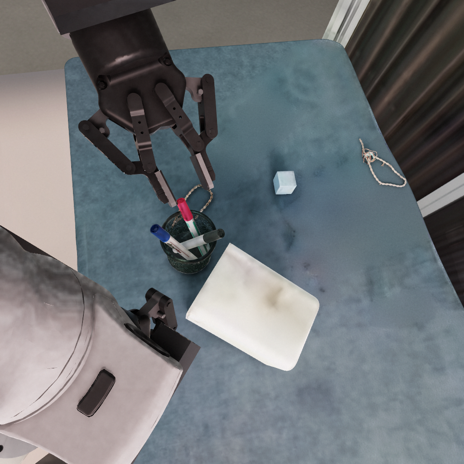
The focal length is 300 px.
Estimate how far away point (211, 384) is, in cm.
48.5
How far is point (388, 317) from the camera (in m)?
0.557
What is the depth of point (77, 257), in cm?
53.1
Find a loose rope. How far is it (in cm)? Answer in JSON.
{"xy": [369, 159], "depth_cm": 66.5}
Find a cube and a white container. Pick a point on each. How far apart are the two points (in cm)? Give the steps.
Cube: pixel (287, 183), depth ~ 59.1 cm
White container: pixel (276, 326), depth ~ 40.4 cm
Offset across the image ~ 22.9 cm
Depth offset = 59.1 - 40.4 = 18.7 cm
Total distance = sqrt(offset across the image**2 + depth offset**2) = sqrt(22.9**2 + 18.7**2) = 29.6 cm
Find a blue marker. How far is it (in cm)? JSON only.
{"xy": [181, 252], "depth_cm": 49.1}
